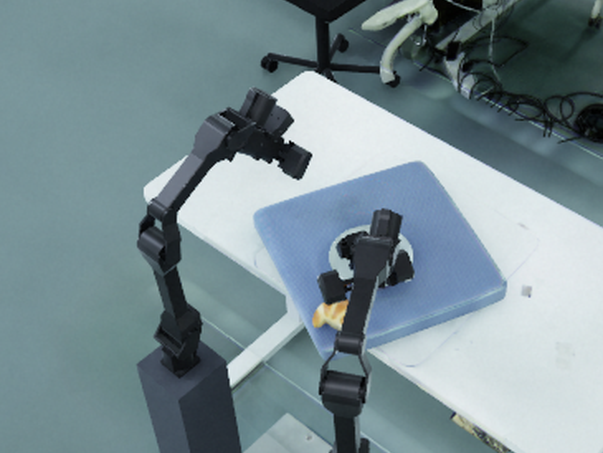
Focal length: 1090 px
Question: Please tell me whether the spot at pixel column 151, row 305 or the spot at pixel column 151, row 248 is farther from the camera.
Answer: the spot at pixel column 151, row 305

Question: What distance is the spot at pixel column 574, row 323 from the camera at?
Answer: about 226 centimeters

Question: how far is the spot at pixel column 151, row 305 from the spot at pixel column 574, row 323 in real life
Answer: about 154 centimeters

